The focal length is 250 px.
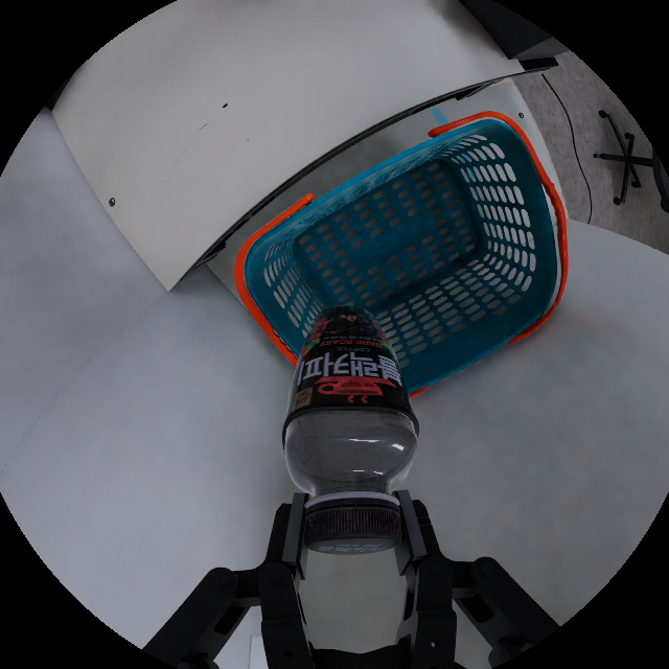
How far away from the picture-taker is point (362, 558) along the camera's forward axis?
191 millimetres

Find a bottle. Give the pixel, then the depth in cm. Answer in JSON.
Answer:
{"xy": [368, 437], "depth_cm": 9.4}

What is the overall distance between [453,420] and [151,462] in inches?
12.83

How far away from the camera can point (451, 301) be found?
1.222 ft

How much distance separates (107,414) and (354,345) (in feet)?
0.759

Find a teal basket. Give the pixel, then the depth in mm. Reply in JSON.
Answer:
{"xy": [421, 366], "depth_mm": 328}

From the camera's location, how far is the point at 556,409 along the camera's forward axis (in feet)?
0.601

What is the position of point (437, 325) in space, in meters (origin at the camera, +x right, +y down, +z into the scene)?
(0.154, -0.013, 0.360)

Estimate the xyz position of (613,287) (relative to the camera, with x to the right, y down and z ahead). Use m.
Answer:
(0.393, -0.066, 0.199)

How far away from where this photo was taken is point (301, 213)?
20.1cm

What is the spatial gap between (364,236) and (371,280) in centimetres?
8.1

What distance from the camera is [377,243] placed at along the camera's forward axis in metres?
0.408

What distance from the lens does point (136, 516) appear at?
13.0 centimetres

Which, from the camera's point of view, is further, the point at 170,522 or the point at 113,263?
the point at 113,263

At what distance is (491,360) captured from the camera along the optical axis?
0.288 meters

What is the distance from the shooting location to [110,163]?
198mm

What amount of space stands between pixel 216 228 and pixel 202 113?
5.98 inches

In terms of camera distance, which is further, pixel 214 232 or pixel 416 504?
pixel 214 232
